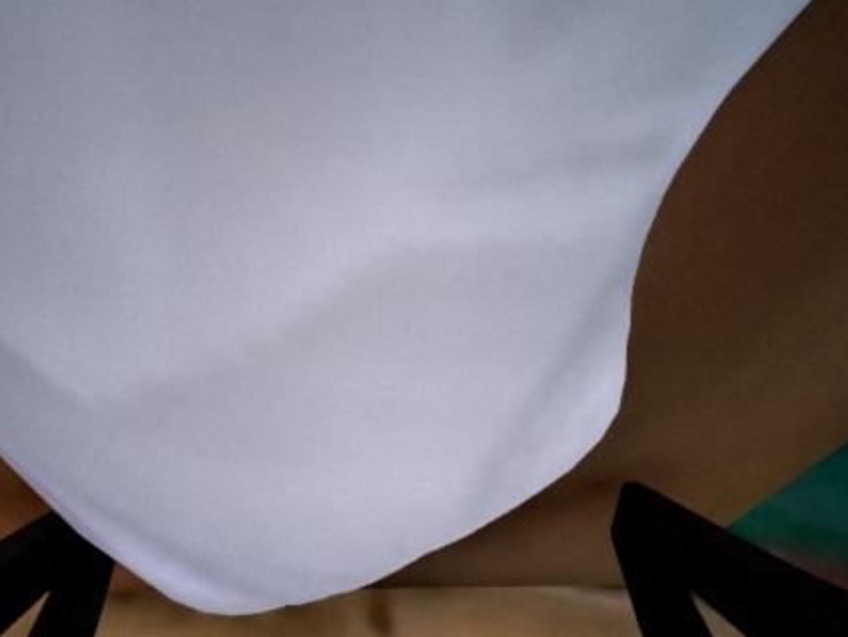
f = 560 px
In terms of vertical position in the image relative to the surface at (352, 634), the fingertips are further up.
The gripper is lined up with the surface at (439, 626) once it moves 0.023 m right and 0.066 m down.
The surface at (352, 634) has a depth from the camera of 0.160 m.
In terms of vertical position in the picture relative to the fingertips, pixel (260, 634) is further down.
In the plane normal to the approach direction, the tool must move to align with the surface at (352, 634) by 0.002 m left and 0.067 m down.
